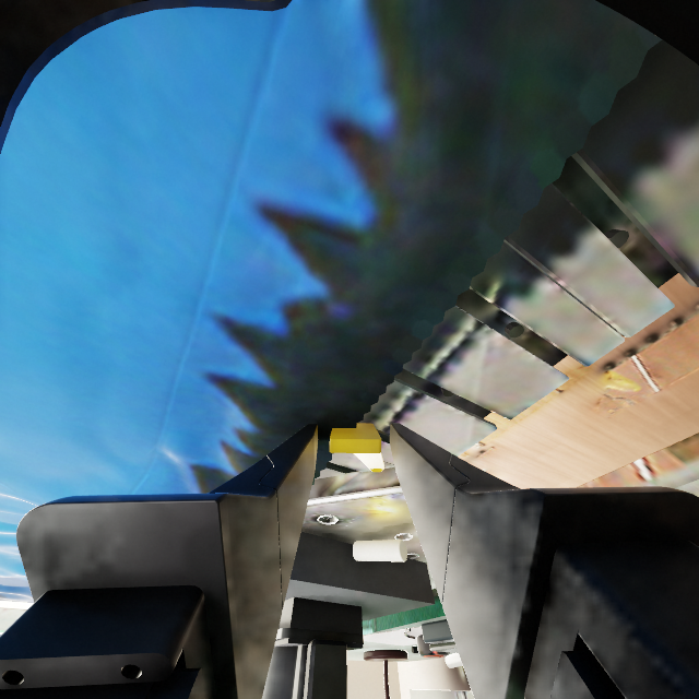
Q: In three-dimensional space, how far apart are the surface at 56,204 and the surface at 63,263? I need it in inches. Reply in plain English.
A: The distance from the surface at 56,204 to the surface at 63,263 is 0.7 inches.
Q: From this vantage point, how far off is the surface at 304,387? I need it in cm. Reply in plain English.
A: The z-distance from the camera to the surface at 304,387 is 9.1 centimetres.
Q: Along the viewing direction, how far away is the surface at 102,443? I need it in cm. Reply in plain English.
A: In camera coordinates, the surface at 102,443 has a depth of 12.2 centimetres.
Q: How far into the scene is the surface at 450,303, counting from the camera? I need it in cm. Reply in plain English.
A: The camera sees the surface at 450,303 at a depth of 7.2 centimetres.
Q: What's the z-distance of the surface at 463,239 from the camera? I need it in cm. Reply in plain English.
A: In this image, the depth of the surface at 463,239 is roughly 6.1 centimetres.
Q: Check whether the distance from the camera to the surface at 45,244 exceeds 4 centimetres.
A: yes
